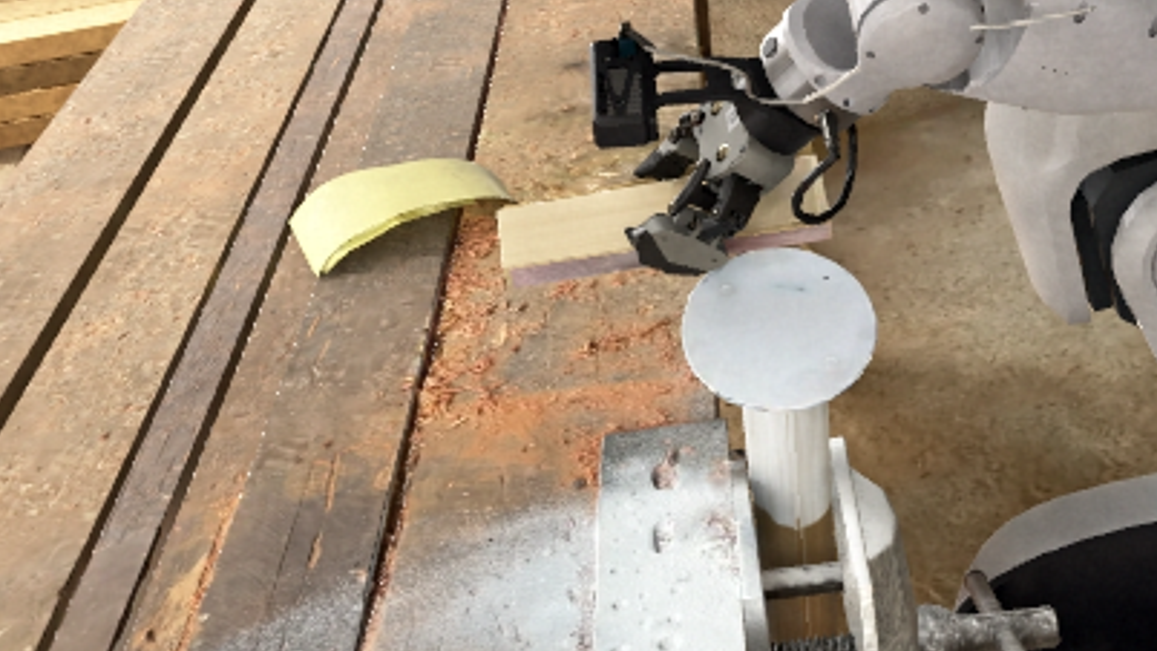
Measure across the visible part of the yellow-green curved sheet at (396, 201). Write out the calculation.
Actual size ≈ 19.6 cm
Opposite edges: (297, 237), (485, 169)
Apparent size = √((485 − 297)² + (237 − 169)²) = 200 px
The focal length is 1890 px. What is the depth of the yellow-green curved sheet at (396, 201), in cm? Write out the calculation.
Distance from the camera = focal length × actual size / apparent size = 1890 × 19.6 / 200 = 185.2 cm
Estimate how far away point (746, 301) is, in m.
1.262
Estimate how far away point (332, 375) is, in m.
1.581
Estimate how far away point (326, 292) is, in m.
1.724
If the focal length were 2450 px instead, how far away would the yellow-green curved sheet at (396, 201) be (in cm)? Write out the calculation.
Distance from the camera = focal length × actual size / apparent size = 2450 × 19.6 / 200 = 240.1 cm
